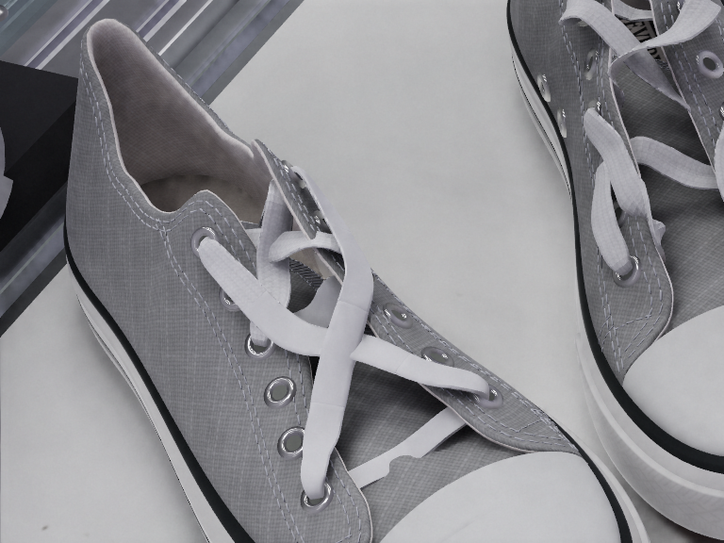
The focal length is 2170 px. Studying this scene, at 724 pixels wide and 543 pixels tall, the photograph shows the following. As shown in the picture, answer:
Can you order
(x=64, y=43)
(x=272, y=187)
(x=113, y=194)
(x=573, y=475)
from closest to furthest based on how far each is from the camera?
(x=573, y=475) < (x=272, y=187) < (x=113, y=194) < (x=64, y=43)

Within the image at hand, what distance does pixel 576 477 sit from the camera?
0.52m

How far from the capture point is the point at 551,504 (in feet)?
1.67

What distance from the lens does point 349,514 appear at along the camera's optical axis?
519 mm

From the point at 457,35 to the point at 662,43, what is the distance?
15.6 centimetres

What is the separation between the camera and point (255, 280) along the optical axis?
0.56m

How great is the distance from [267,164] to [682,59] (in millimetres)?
118

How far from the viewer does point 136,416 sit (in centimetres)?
62.1

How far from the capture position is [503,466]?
0.52m

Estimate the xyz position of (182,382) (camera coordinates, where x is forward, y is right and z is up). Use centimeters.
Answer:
(57.3, -4.8, -2.9)

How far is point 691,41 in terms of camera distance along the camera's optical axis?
591 millimetres

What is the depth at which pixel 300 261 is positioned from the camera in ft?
2.08

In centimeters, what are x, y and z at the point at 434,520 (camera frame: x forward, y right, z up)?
(51.1, 1.7, -5.9)

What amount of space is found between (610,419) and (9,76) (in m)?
0.27

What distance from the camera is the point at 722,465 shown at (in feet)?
1.69

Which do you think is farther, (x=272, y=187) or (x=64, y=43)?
(x=64, y=43)

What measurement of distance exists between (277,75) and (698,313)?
0.746 ft

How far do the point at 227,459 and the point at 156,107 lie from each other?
14.1 cm

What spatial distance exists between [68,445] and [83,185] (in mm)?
75

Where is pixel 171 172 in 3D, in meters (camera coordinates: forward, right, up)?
(0.672, -0.059, 0.031)

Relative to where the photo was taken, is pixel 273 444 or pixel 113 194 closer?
pixel 273 444

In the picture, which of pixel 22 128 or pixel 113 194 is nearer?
pixel 113 194

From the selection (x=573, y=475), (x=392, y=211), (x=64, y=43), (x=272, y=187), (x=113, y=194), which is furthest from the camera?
(x=64, y=43)
